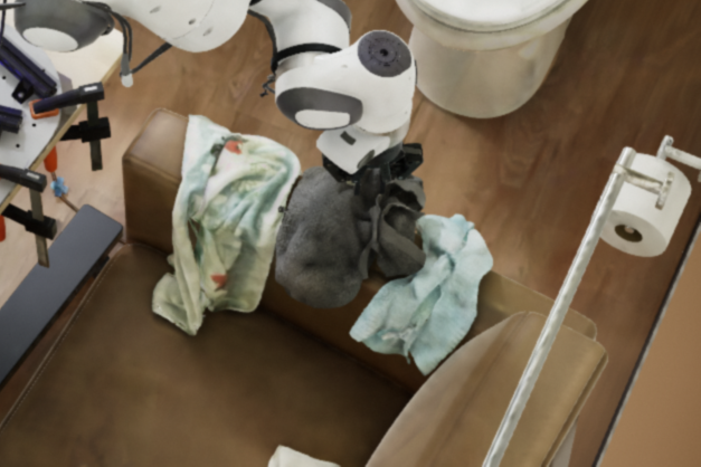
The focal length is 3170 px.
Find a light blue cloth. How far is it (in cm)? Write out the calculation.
Pixel: (452, 280)
Edges: (395, 354), (473, 223)
Apparent span = sqrt((473 - 395)^2 + (354 - 223)^2) = 152 px
Actual span ≈ 21.3 cm
Depth = focal length * actual span / apparent span = 3170 * 21.3 / 152 = 444.2 cm
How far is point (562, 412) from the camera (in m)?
4.143
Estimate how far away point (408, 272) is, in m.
4.365
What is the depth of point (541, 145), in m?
5.315
